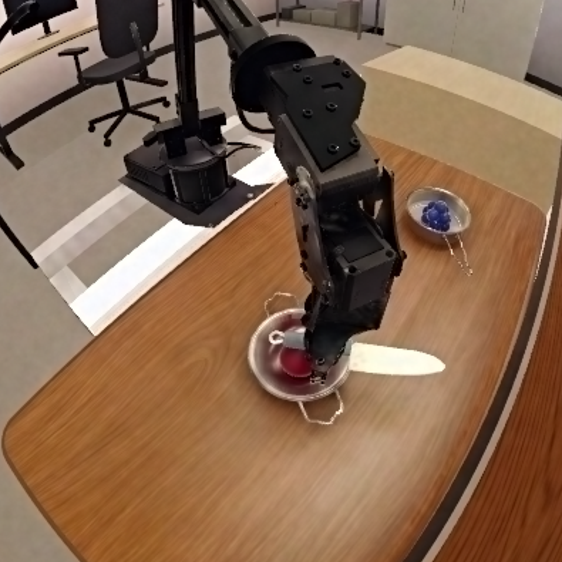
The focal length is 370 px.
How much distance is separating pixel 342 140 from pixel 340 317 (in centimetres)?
12.1

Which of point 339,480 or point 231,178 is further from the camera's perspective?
point 231,178

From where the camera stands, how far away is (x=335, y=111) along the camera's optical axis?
0.526 ft

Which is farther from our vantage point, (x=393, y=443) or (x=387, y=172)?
(x=393, y=443)

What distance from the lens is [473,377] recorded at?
13.36 inches

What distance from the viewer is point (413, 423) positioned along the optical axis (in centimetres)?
31.7

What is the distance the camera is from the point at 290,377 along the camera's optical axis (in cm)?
35.3

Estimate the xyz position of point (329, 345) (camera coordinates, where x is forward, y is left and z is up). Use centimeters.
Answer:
(23.3, -3.1, -4.1)

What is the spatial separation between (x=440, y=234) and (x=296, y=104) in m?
0.342

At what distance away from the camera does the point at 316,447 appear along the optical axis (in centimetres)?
31.0

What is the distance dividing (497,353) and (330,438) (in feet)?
0.682

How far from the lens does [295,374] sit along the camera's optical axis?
347 millimetres

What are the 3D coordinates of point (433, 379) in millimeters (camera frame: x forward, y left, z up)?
(343, -154, -102)

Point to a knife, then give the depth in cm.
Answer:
(369,362), 28.8 cm

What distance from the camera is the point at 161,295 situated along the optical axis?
42.3 cm

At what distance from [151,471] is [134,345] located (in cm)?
14.2

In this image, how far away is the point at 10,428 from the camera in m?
0.311

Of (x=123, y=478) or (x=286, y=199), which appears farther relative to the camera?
(x=286, y=199)
